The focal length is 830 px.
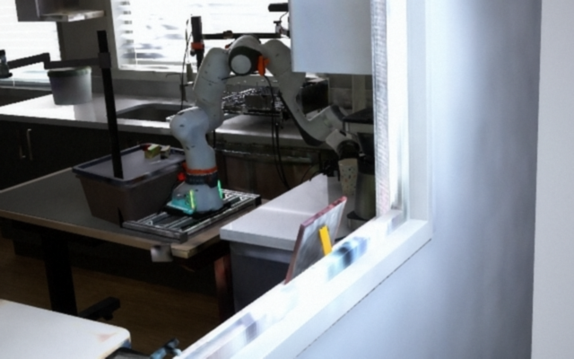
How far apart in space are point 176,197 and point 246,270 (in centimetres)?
64.5

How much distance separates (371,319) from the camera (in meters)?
1.711

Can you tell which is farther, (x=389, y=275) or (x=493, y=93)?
(x=493, y=93)

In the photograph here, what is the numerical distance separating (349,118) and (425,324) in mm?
681

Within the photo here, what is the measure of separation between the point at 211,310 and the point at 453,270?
221.4cm

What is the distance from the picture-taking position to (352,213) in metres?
2.519

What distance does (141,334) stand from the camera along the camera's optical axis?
3.935 m

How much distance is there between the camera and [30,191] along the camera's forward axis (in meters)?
3.605

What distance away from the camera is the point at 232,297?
124.68 inches

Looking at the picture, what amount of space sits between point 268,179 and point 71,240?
953 mm

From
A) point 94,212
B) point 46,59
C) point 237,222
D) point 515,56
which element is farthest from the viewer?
point 94,212

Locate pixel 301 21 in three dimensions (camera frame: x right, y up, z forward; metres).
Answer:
(0.040, 0.431, 2.250)

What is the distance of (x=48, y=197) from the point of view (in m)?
3.506

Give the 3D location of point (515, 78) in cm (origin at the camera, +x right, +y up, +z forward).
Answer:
(67.4, 29.8, 243.6)

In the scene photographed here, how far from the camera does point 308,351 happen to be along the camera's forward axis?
1485 mm

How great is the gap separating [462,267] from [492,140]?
380mm

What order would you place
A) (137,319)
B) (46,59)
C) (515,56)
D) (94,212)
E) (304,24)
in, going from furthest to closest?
(137,319) → (94,212) → (46,59) → (515,56) → (304,24)

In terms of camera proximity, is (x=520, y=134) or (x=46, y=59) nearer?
(x=520, y=134)

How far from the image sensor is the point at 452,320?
2.159 metres

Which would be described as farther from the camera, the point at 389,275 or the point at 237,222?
the point at 237,222

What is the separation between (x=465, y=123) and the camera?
2.097 m

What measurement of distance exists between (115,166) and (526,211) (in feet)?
4.801

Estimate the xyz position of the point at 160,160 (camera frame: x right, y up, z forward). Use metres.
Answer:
(-0.508, 0.077, 3.305)
